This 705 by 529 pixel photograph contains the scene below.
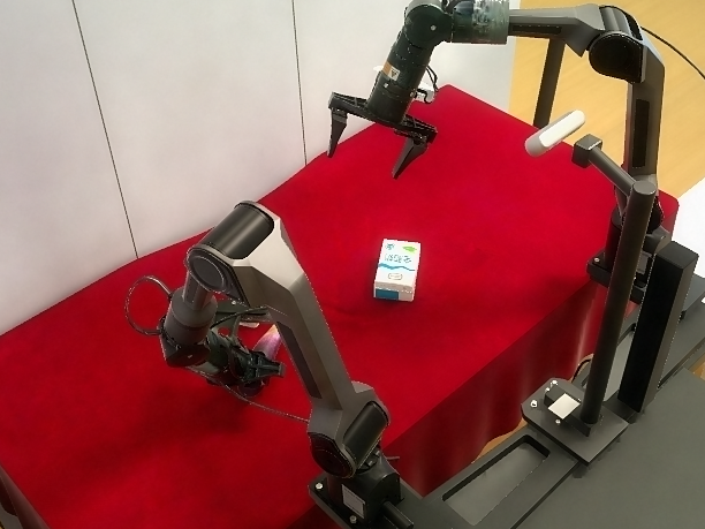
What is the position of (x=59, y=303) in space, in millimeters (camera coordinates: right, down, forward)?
(-507, 68, 1544)

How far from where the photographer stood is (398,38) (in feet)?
4.065

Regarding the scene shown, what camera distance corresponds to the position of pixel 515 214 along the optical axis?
5.495ft

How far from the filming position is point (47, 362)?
1.445 meters

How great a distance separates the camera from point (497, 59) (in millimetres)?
2134

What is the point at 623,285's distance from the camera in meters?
1.042

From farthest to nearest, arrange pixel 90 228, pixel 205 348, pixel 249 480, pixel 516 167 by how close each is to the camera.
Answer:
pixel 516 167 → pixel 90 228 → pixel 249 480 → pixel 205 348

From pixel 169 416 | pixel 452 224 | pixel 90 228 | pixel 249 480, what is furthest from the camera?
pixel 452 224

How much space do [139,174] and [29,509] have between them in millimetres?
576

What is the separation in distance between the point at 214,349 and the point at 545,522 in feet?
1.621

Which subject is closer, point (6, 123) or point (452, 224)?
point (6, 123)

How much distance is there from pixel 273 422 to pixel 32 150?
21.80 inches

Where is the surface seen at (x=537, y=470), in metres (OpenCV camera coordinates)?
(0.251, 0.280, 1.211)

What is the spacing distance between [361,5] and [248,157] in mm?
363

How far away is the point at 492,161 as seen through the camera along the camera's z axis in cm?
179.8

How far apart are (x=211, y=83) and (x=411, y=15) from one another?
0.481 m

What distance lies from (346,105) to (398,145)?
0.581 m

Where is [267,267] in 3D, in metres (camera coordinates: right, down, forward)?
(-0.089, 0.004, 0.943)

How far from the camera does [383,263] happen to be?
1528 millimetres

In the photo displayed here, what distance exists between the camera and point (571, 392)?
129.2 centimetres

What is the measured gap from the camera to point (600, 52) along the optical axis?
118.8 cm

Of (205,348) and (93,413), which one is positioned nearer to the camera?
(205,348)

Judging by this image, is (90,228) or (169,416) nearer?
(169,416)
